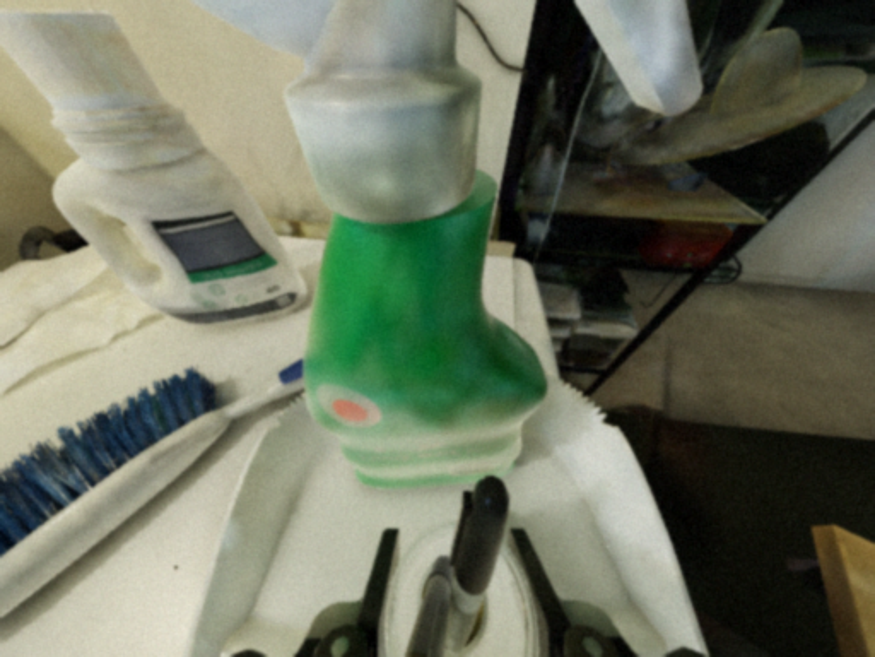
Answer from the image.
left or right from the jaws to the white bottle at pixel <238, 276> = left
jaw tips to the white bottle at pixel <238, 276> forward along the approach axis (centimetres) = 14.3
